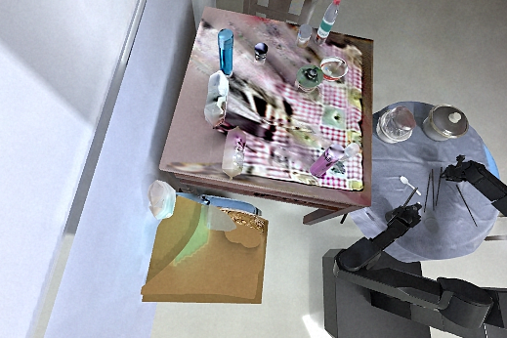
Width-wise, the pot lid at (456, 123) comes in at 183 millimeters.
